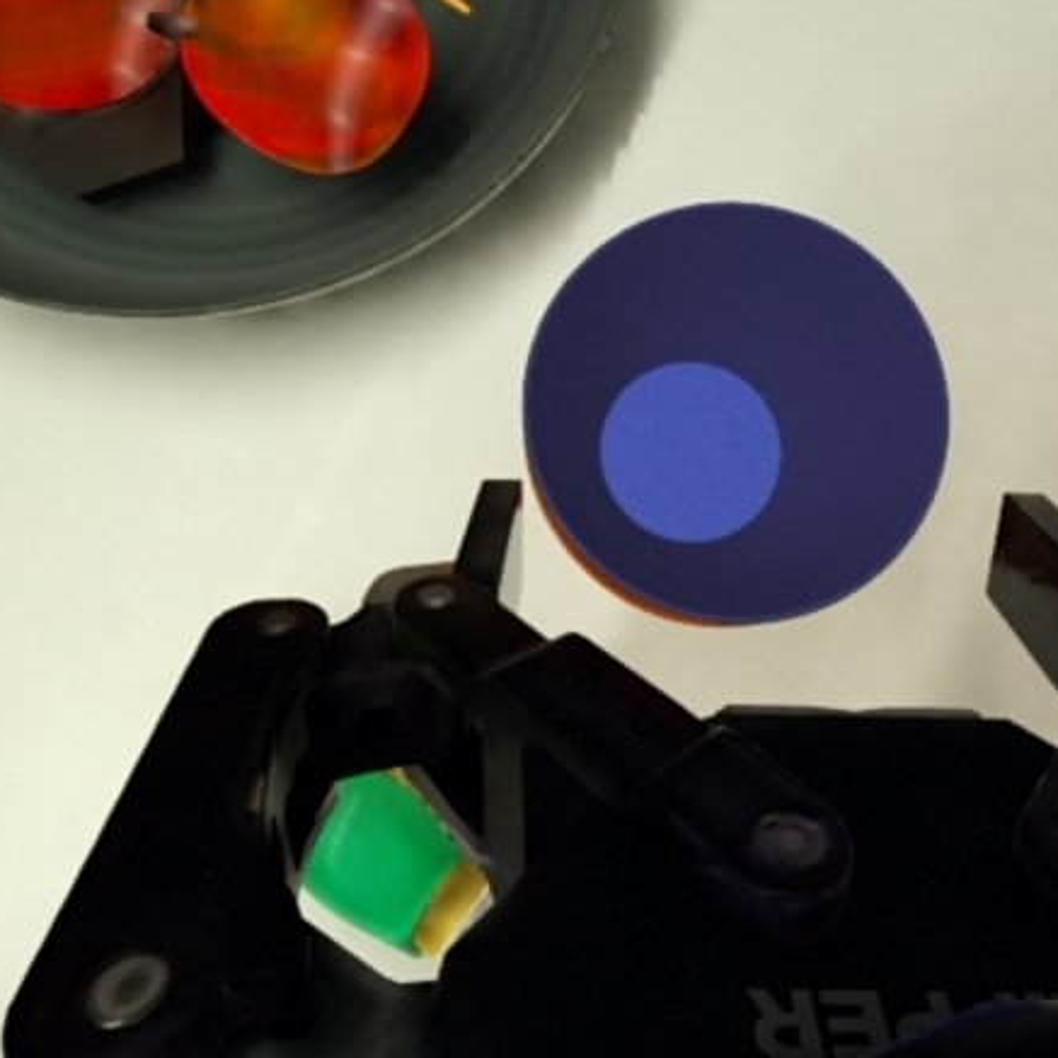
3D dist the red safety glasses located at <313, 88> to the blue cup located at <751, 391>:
14.0 centimeters
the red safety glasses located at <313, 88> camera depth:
23.5 centimeters
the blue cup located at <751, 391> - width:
7.9 centimeters
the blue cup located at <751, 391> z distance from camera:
24.3 centimeters
